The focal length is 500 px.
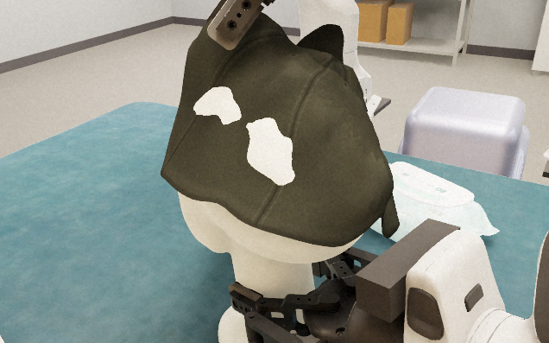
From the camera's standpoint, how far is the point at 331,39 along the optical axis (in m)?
0.432

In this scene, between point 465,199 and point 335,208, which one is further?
point 465,199

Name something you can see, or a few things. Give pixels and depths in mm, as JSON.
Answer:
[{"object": "dark baseball cap", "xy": [325, 198], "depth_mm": 316}]

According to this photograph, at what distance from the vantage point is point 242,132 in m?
0.331

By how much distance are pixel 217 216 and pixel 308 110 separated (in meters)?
0.107

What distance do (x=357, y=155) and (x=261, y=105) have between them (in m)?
0.071

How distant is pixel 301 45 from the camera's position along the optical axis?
1.442 ft

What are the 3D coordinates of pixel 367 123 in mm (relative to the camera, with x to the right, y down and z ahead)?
(62, -32, 333)

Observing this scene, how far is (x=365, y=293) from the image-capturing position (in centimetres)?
30.8

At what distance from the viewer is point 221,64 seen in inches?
14.03

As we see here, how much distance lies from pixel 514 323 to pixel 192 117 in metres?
0.256

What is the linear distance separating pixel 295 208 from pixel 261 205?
2.2 centimetres

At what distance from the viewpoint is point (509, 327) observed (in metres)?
0.300

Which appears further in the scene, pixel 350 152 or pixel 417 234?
pixel 417 234

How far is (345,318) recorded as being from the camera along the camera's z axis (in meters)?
0.374

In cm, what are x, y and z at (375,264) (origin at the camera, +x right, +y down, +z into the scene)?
(6.4, 6.0, 31.7)

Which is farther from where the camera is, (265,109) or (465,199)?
(465,199)

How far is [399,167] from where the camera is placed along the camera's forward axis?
69.3 centimetres
